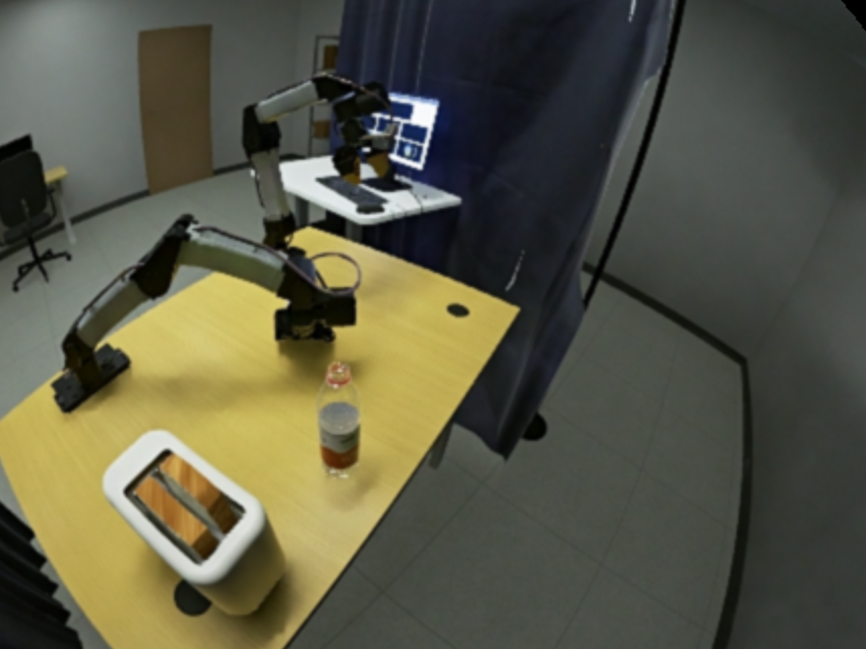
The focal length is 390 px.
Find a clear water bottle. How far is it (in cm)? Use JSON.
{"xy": [334, 421], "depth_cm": 50.3}
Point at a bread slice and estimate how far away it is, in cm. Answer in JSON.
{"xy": [152, 492], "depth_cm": 33.9}
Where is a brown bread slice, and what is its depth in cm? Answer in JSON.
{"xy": [185, 480], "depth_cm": 34.6}
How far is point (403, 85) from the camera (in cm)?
149.1
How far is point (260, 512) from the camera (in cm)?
38.4
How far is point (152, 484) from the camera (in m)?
0.346
